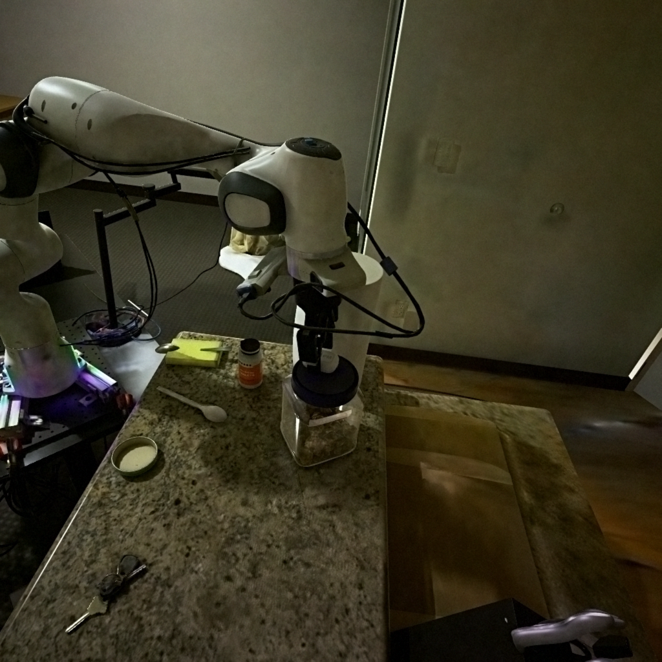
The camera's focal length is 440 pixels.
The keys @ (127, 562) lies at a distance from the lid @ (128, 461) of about 182 millimeters.
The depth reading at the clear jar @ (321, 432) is 746 millimeters.
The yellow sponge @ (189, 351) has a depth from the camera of 987 millimeters.
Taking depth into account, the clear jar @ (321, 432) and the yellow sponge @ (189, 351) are 406 millimeters apart.
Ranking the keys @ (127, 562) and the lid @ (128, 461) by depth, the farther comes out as the lid.
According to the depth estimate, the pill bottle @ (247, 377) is 918 millimeters from the camera.
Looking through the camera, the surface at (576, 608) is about 759 millimeters away.
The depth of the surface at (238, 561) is 656 millimeters.
